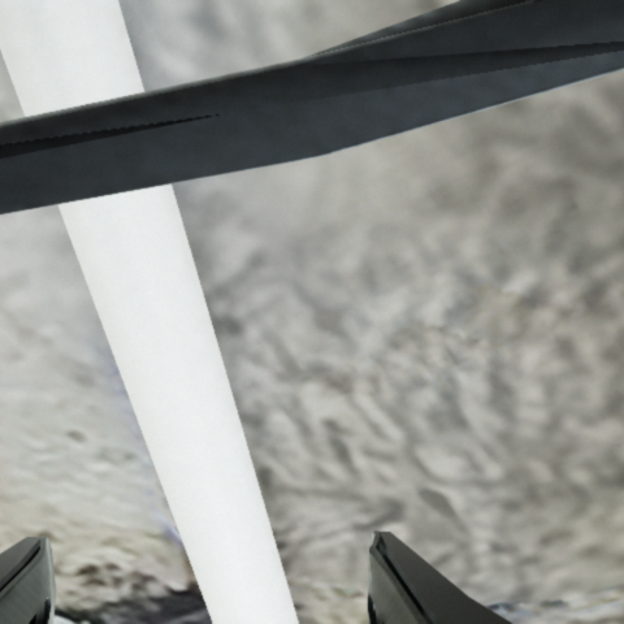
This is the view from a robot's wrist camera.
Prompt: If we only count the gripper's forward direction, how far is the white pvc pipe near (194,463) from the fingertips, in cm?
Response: 7.4

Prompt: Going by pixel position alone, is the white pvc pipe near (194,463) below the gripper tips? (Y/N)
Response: N

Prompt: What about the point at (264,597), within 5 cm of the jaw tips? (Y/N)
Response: N

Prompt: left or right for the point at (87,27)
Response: left

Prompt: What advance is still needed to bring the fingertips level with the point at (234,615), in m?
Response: 0.084

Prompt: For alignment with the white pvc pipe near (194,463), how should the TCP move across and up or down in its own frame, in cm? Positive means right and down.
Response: [-0.9, 2.2]

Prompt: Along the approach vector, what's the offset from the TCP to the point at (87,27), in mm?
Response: 60

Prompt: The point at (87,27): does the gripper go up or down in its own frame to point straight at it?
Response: up

